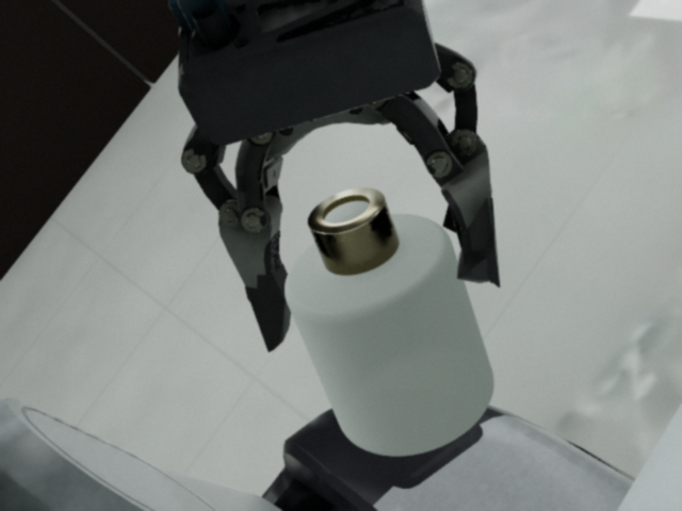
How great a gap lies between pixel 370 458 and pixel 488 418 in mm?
122

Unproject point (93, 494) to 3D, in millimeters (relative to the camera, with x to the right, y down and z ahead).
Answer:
(-101, 97, 437)

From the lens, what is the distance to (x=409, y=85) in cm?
28.5

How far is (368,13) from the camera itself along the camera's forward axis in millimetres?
278

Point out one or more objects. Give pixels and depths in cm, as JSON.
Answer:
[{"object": "white bottle", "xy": [388, 401], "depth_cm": 39.6}]

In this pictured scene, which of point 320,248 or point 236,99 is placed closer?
point 236,99

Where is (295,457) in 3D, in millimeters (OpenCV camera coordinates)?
(-47, 208, 1107)

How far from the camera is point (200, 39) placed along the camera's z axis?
288mm

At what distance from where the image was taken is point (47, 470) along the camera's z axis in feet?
1.43

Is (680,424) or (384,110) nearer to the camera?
(680,424)

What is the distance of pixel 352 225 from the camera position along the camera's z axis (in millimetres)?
379

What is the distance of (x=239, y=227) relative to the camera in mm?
400

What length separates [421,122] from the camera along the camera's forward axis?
1.209ft

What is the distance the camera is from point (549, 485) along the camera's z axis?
88.8 cm

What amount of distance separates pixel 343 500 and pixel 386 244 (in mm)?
685

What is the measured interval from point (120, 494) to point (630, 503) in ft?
0.75

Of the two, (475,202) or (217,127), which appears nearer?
(217,127)
